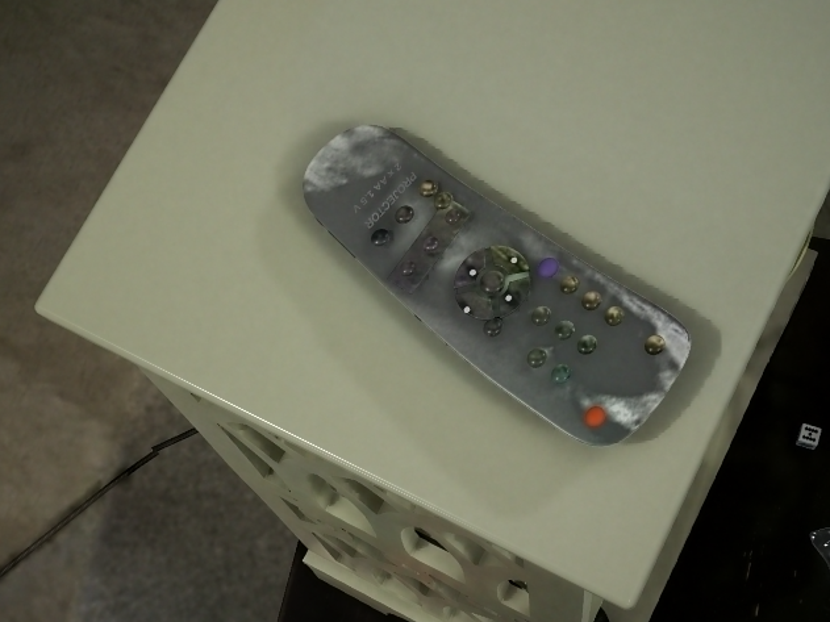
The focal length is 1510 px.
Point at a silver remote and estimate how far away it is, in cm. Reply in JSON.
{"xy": [543, 334], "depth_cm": 54.1}
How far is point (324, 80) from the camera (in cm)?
61.1
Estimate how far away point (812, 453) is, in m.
1.265
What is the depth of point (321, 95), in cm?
60.9
